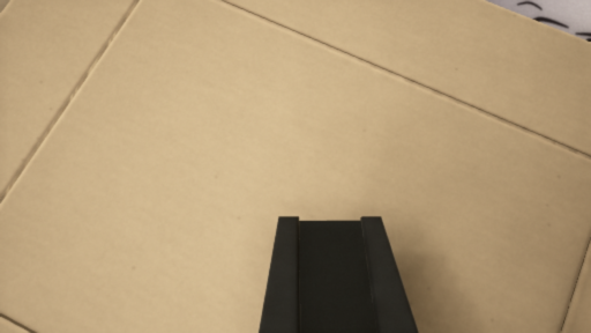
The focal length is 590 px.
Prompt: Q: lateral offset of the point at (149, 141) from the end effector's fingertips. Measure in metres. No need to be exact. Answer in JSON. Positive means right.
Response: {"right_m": -0.05}

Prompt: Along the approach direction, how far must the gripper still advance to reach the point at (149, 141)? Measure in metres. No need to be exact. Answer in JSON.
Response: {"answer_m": 0.06}

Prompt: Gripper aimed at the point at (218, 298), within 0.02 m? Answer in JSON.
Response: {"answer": false}

